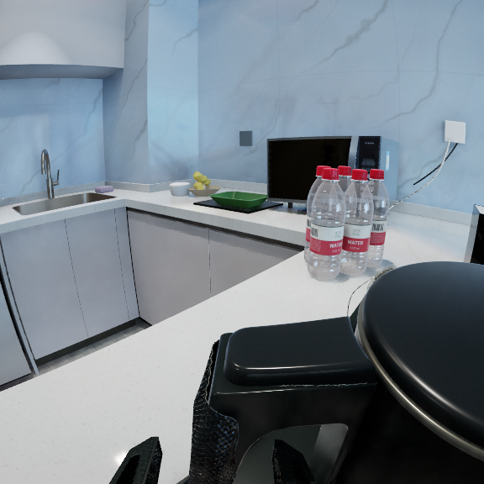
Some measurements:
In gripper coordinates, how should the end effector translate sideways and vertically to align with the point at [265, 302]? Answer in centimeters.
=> 6.2 centimetres right, then 12.8 centimetres down
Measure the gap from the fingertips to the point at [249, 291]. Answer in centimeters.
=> 42.6 centimetres
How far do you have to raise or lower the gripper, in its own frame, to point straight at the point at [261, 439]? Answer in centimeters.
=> 13.3 centimetres down
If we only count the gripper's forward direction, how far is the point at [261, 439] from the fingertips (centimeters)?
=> 10.8 centimetres
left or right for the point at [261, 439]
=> right
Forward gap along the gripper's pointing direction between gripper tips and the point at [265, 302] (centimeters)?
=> 36.6 centimetres
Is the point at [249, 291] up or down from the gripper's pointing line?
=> down
